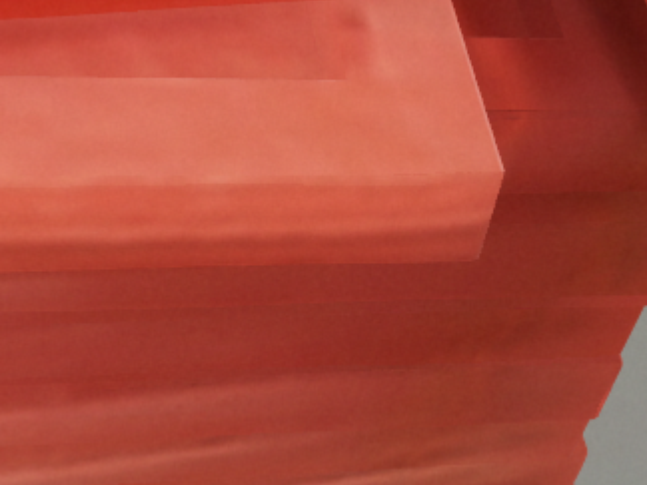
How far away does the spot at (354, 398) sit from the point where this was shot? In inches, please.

approximately 13.4 in

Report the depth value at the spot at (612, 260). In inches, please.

approximately 11.4 in

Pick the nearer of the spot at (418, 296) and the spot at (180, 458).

the spot at (418, 296)

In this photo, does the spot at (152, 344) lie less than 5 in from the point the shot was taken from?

no

